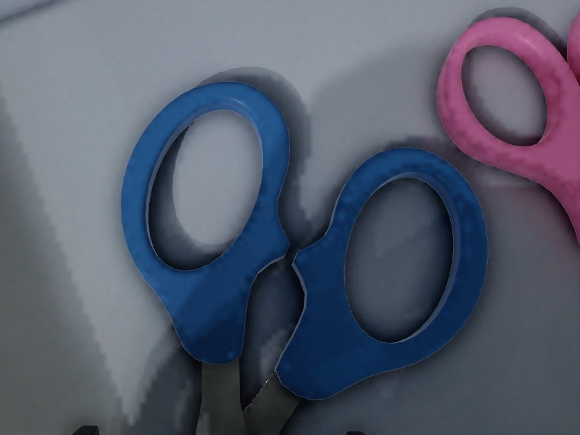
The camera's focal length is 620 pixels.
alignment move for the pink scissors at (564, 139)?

right 7.0 centimeters / up 4.9 centimeters

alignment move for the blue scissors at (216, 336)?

left 0.1 centimeters / up 1.6 centimeters

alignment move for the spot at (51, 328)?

left 3.5 centimeters / up 1.3 centimeters

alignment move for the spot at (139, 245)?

left 1.6 centimeters / up 3.1 centimeters

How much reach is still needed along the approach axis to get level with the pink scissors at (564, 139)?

~3.6 centimeters

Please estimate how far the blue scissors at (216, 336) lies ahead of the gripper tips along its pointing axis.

~1.4 centimeters

